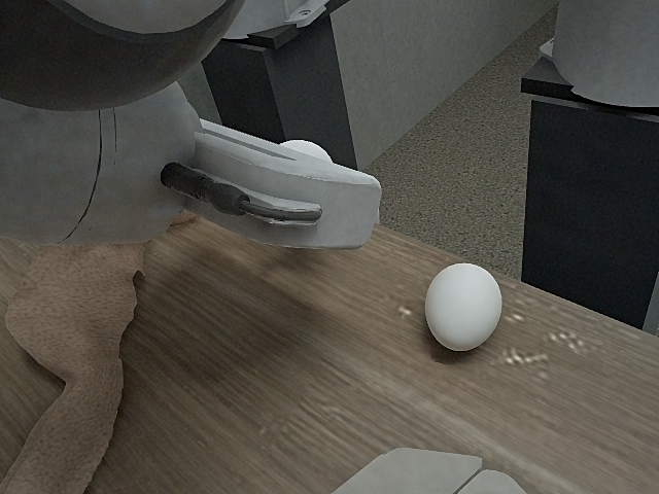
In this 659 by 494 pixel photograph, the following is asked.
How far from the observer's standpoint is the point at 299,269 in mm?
427

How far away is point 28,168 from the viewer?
0.677ft

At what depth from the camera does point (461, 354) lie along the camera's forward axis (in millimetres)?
346

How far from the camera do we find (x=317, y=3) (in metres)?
0.783

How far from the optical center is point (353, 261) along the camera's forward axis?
1.386 ft

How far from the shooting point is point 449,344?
0.328 metres

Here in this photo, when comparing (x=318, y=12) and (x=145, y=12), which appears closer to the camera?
(x=145, y=12)

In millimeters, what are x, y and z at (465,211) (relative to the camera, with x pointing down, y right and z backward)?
(-107, 412, -1739)

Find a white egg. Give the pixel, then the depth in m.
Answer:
[477, 300], 0.323 m

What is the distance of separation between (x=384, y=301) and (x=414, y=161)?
1.644m

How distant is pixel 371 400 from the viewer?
0.334m

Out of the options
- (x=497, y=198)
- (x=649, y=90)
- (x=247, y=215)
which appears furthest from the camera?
(x=497, y=198)

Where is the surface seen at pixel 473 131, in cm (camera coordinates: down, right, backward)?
(-41.1, 51.0, -204.7)

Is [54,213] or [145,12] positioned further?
[54,213]

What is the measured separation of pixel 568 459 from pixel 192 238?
1.055ft

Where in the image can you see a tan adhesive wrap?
[84,284]

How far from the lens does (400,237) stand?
433 mm

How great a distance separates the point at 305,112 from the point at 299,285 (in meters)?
0.486

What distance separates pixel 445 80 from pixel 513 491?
2113mm
